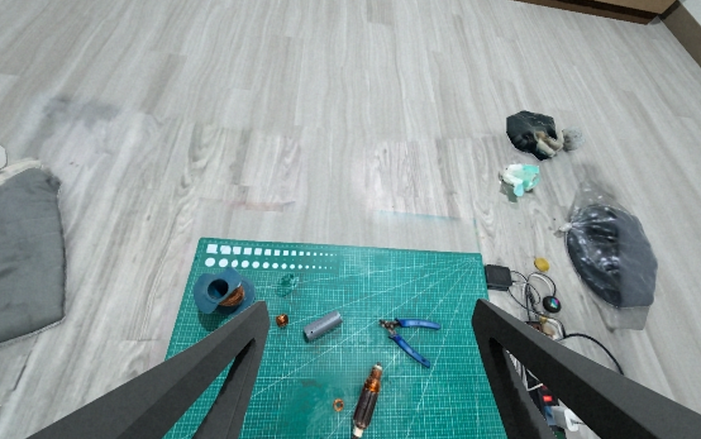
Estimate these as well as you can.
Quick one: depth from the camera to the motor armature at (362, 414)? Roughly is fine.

15 inches

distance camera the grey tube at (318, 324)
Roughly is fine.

17 inches

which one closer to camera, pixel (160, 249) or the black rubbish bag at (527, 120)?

pixel (160, 249)

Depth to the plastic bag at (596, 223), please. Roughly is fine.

35 inches

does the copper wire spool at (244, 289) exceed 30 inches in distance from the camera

no

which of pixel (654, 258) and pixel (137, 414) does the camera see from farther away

pixel (654, 258)

